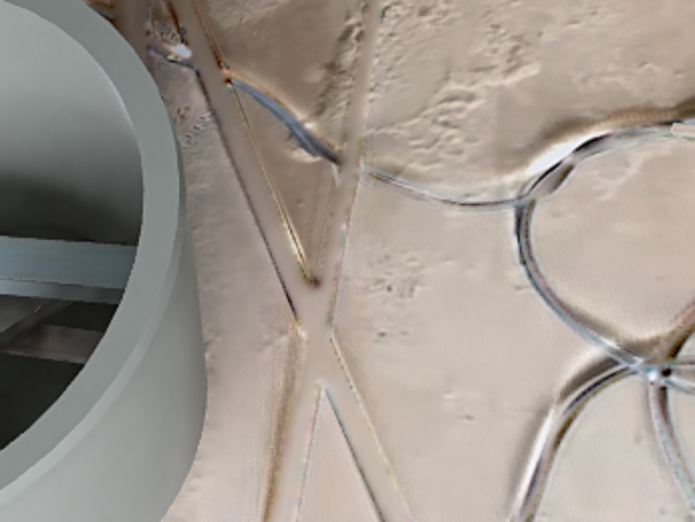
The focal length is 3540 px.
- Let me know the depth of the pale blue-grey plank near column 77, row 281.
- ~256cm
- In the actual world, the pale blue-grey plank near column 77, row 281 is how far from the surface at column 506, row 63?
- ~40cm
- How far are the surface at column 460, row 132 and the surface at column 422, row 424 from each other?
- ~25cm
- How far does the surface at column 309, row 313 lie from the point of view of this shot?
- ~267cm
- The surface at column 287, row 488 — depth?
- ~260cm
